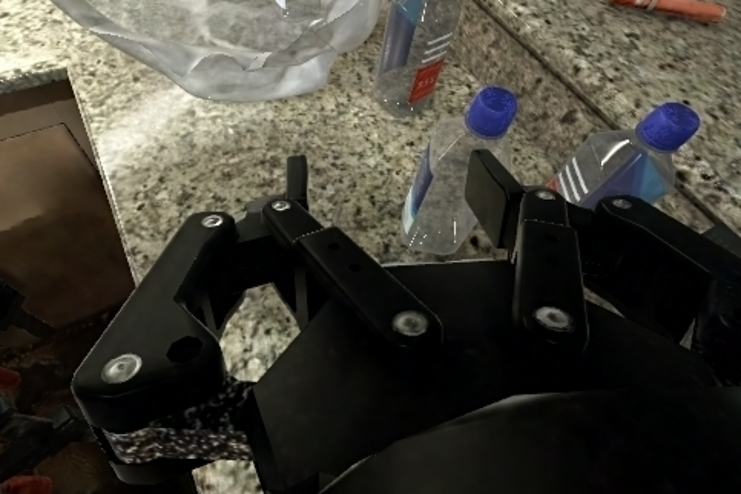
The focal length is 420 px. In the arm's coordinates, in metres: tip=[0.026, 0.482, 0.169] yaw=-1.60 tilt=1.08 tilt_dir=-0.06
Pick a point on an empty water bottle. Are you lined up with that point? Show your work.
Empty water bottle: at (422, 20)
Spot straight below the gripper: (338, 333)
Gap right in the picture ≈ 0.088 m
Gap up in the picture ≈ 0.264 m
Picture right, in the arm's axes = (cos(yaw), sin(yaw)) = (cos(-1.60), sin(-1.60)) = (-0.029, -1.000)
Picture up, in the arm's axes = (-sin(yaw), cos(yaw)) = (1.000, -0.029)
Move = gap right × picture right + gap up × picture up = 0.088 × (-0.029, -1.000) + 0.264 × (1.000, -0.029) = (0.261, -0.096) m
Goal = tip + move = (0.026, 0.482) + (0.261, -0.096) = (0.287, 0.386) m
Distance to move = √(0.261² + (-0.096)²) = 0.278 m
Lined up (within 0.02 m)? 0.278 ≥ 0.02, so no
